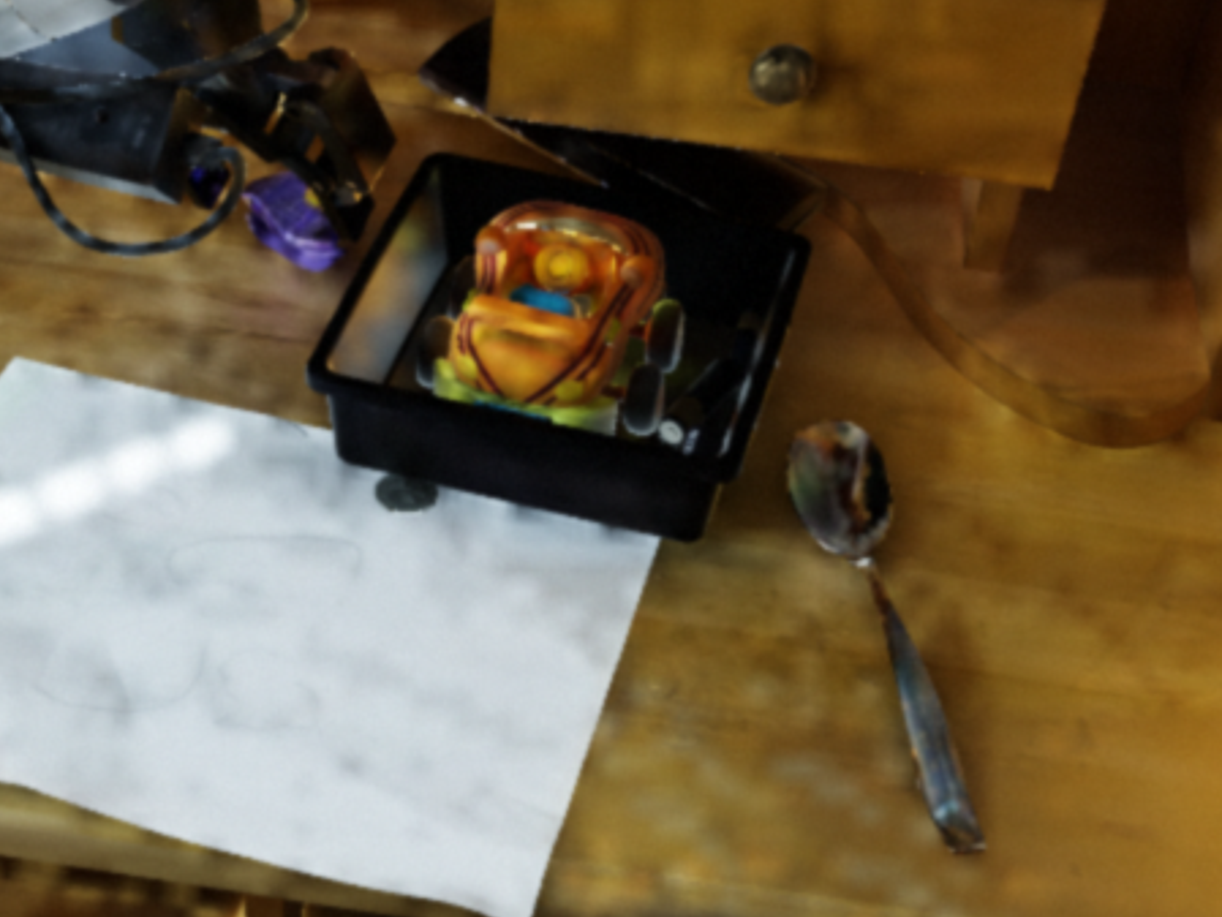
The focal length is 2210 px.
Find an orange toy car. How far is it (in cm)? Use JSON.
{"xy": [559, 338], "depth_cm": 83.6}
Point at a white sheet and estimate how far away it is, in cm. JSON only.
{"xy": [246, 551], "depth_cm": 83.4}
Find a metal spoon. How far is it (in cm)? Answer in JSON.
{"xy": [820, 496], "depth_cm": 88.2}
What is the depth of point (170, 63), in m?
0.831
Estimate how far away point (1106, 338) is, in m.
0.944
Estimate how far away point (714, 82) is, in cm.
76.4
